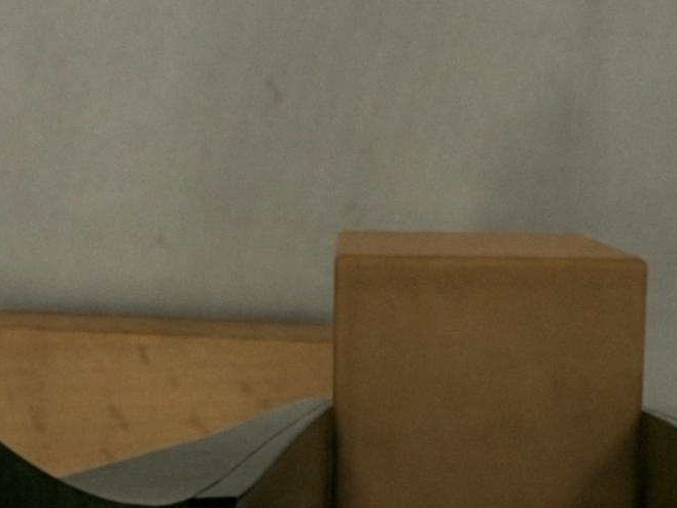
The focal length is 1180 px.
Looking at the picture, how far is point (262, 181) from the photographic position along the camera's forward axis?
0.193m

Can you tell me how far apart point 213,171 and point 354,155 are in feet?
0.075

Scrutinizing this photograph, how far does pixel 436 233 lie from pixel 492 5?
0.210 ft

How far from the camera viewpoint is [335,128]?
0.625ft

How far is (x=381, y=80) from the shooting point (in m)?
0.189

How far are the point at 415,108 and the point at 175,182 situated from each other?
0.040 m

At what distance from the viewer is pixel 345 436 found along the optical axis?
11.2 cm

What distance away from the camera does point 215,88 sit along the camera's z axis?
0.191 m

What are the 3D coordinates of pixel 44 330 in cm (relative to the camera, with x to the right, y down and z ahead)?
(-4.4, 1.2, 18.2)

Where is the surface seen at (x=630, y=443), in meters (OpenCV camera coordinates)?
(0.028, 0.018, 0.112)

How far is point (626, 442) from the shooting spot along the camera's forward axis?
11.2 cm

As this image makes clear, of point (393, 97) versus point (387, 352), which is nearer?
point (387, 352)

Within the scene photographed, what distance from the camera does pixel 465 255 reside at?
0.111 metres

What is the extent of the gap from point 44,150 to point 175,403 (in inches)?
1.84

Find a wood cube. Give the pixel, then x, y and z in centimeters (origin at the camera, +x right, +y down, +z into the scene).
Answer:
(506, 402), at (1.6, 1.4, 11.1)

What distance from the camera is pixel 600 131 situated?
18.7cm
